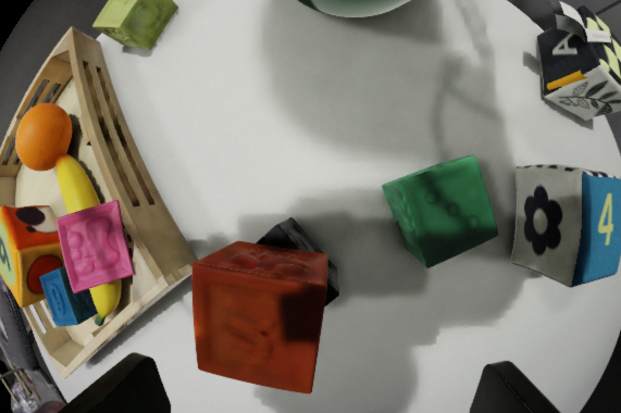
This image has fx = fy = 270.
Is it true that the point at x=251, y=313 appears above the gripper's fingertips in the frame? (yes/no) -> yes
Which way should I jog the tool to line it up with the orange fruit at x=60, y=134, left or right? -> left
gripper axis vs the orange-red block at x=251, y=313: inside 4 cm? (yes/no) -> yes
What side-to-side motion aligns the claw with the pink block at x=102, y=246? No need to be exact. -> left by 15 cm
